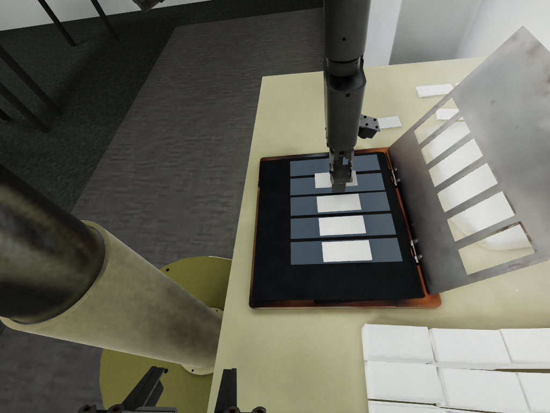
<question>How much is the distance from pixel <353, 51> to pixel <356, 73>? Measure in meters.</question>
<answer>0.030</answer>
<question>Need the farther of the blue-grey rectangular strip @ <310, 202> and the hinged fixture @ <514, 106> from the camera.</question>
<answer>blue-grey rectangular strip</answer>
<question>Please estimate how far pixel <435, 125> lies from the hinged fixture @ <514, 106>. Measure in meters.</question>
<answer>0.248</answer>
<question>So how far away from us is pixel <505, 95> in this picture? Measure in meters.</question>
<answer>0.357</answer>
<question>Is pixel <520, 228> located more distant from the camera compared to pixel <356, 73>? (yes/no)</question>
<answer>yes</answer>
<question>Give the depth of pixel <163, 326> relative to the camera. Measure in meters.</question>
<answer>0.511</answer>
